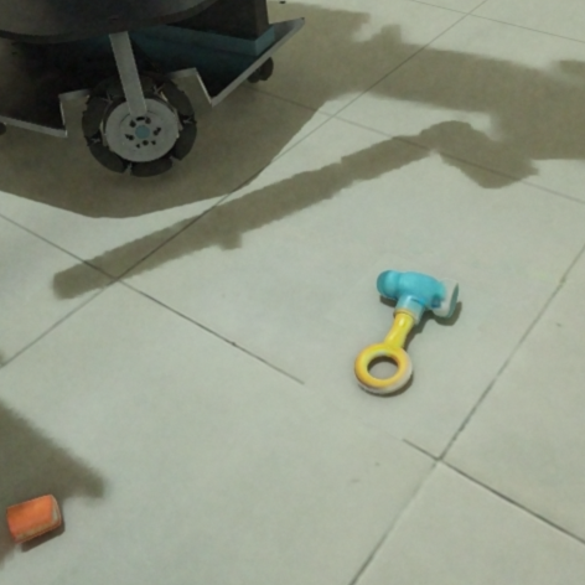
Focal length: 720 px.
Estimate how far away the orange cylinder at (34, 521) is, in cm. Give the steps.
Actual size ~ 3.1 cm
Endpoints: (28, 500), (39, 534)
Apparent size = sqrt((39 - 28)**2 + (534 - 500)**2) = 36 px
Distance = focal length * actual size / apparent size = 720 * 3.1 / 36 = 62.0 cm
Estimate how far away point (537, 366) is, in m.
0.76
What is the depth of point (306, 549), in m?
0.62
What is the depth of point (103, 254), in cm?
91.0
